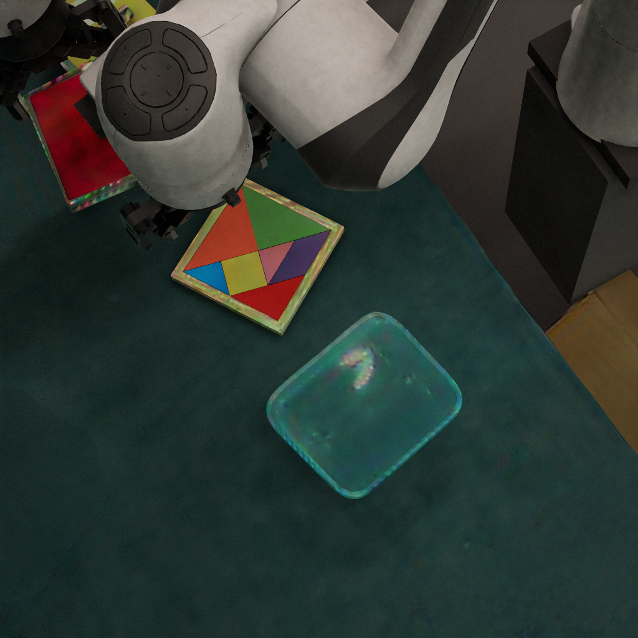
From this vantage point, how far off is the wooden tangram puzzle at column 201, row 289, in centimeters?

Roughly 123.1 centimetres

Of the surface at column 407, row 135 and the surface at column 436, row 615, which sits deeper in the scene?

The surface at column 436, row 615

is the camera less than 200 centimetres away from the surface at column 190, row 219
(Y/N)

Y

Tell me the distance from the viewpoint to the surface at column 440, row 236. [centimeters]

Roughly 124.3 centimetres

Checking: how far is the surface at column 266, row 209 from my camera right now, in centimeters?

Roughly 125.4 centimetres

Compute the depth of the surface at column 478, row 539 in camera coordinates. [centimeters]

Roughly 114.5 centimetres

Looking at this photo, what's the depth of the surface at column 487, row 569, in centimeters?

Roughly 113.6 centimetres

